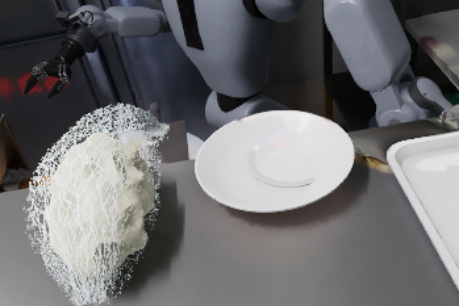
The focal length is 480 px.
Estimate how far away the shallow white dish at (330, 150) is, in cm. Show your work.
True span ≈ 19.4 cm
Opposite edges: (195, 161), (353, 161)
Span in the image = 353 − 195 = 158 px
Distance from the camera = focal length × true span ÷ span in the image = 480 × 19.4 ÷ 158 = 58.9 cm
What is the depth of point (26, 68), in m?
2.059
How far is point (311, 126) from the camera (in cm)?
64.0
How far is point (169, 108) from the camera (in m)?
2.237
